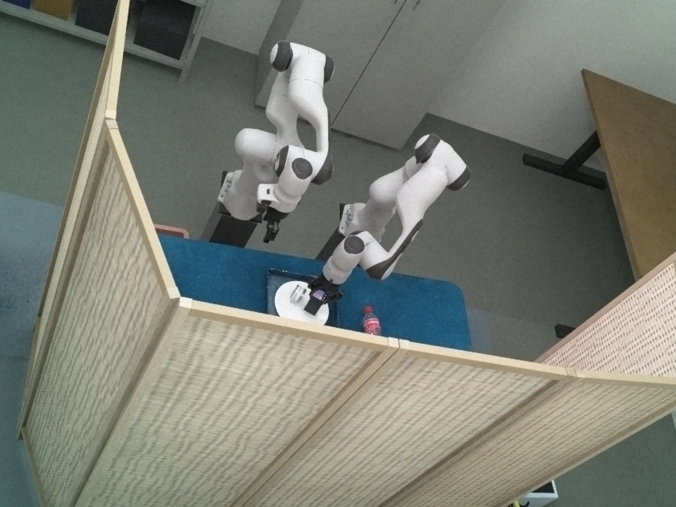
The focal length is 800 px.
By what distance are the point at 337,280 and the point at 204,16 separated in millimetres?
1914

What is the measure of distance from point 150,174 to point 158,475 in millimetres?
1962

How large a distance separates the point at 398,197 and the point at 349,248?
23.6cm

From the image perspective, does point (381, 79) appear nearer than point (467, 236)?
Yes

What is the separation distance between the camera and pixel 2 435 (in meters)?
2.932

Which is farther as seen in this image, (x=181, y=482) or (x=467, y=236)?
(x=467, y=236)

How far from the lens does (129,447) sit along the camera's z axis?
6.804 ft

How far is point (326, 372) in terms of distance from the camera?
69.74 inches

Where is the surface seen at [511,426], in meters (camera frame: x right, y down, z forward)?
(0.446, 0.445, 2.046)

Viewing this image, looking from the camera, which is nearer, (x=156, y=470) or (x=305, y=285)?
(x=156, y=470)

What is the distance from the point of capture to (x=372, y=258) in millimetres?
2639

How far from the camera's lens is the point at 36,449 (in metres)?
2.764

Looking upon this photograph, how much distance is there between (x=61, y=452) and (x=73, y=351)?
453mm

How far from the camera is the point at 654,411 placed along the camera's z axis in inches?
84.34

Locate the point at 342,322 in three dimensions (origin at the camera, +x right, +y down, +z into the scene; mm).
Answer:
(18, 254, 2958)

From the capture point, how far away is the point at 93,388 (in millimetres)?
2072

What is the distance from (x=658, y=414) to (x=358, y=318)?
1.186 meters

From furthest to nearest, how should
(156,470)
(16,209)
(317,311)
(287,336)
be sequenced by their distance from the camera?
(16,209) → (317,311) → (156,470) → (287,336)

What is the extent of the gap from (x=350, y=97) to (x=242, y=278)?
178.8cm

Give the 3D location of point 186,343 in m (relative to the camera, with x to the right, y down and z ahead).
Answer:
(-0.310, 0.185, 1.645)

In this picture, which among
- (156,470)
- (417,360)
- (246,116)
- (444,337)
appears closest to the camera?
(417,360)

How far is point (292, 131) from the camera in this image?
2.782 metres

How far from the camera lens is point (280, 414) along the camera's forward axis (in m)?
1.941
